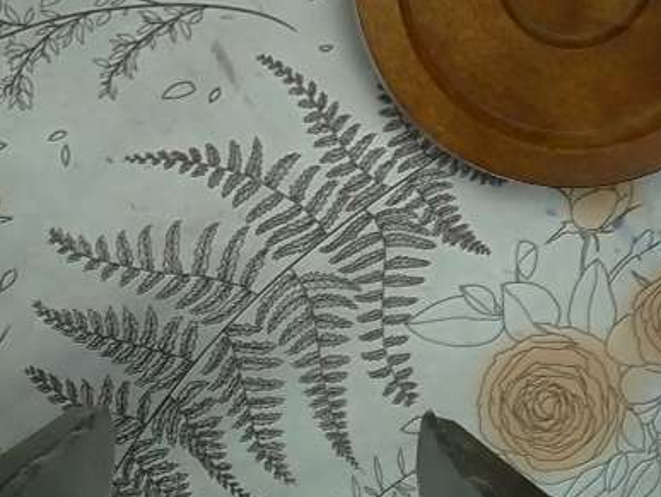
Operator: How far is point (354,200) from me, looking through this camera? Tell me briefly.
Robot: Estimated at 24.3 centimetres.
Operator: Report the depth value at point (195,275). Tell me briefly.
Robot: It's about 24.4 centimetres away.
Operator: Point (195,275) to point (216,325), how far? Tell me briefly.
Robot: Estimated: 1.4 centimetres.
